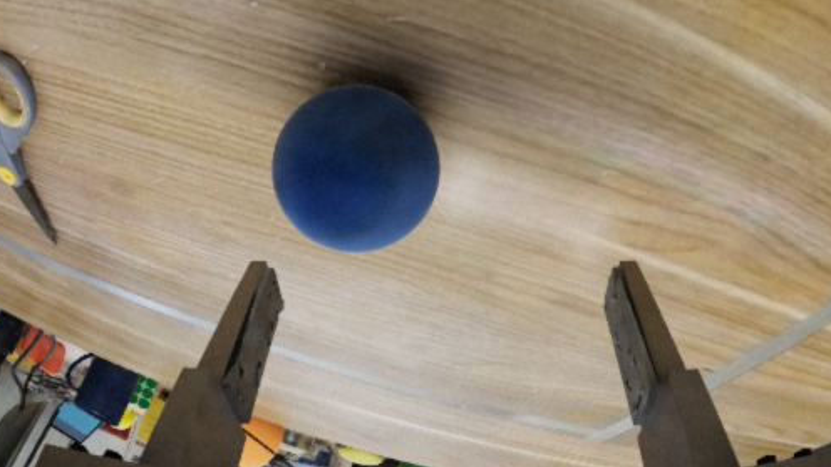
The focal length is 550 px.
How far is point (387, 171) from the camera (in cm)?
16.2
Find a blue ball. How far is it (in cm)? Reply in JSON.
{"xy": [329, 149], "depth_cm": 15.8}
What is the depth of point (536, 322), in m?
0.309
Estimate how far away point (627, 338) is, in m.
0.120
